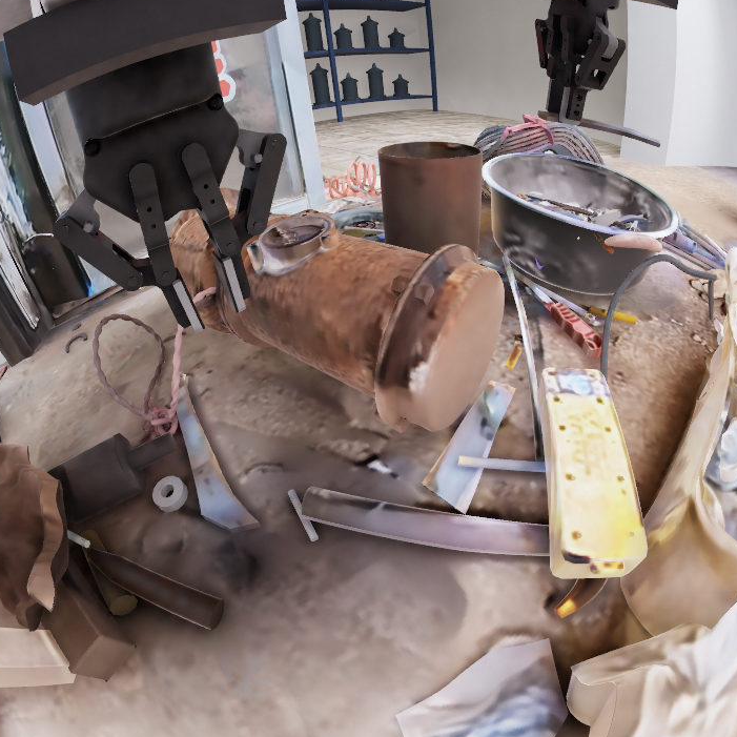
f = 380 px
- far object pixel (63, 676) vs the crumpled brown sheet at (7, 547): crumpled brown sheet at (7, 547)
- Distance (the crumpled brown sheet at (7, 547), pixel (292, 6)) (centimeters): 103.5
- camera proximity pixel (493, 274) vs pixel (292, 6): pixel (493, 274)
